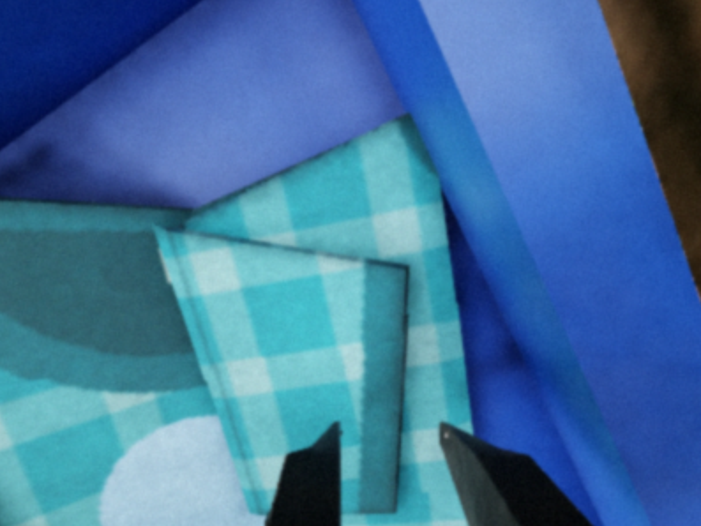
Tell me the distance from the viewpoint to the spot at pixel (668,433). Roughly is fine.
3 inches
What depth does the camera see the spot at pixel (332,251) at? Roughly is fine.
5 inches
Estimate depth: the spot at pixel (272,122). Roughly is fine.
5 inches
